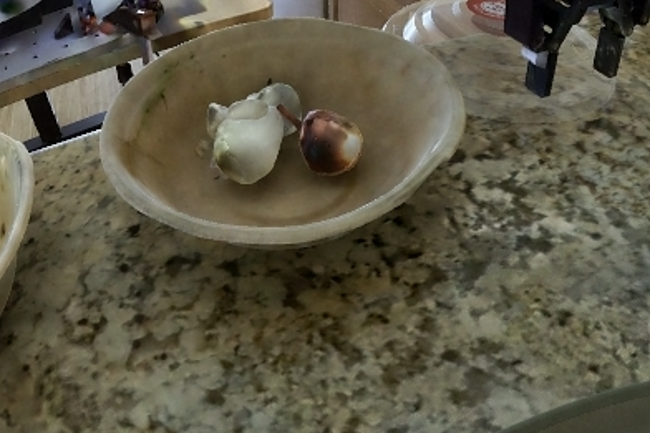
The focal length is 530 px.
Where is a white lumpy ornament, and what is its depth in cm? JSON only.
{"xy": [251, 145], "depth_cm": 29.1}
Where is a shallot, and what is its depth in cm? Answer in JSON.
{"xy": [324, 145], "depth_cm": 30.2}
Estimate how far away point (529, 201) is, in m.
0.31
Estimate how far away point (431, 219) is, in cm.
30.2
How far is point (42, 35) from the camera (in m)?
0.56
